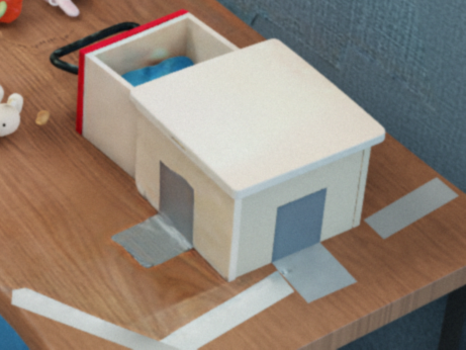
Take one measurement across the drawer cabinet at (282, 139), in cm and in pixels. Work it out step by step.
Real size ≈ 19.1 cm
Edge pixels: (147, 199), (359, 106)
Apparent size = √((359 − 147)² + (199 − 106)²) = 232 px
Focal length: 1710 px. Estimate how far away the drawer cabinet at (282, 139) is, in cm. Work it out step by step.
Depth = focal length × real size / apparent size = 1710 × 19.1 / 232 = 140.8 cm
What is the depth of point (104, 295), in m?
1.341
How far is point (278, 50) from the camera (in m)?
1.441
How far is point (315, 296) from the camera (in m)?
1.343
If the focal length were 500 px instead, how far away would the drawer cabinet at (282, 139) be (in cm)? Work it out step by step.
Depth = focal length × real size / apparent size = 500 × 19.1 / 232 = 41.2 cm
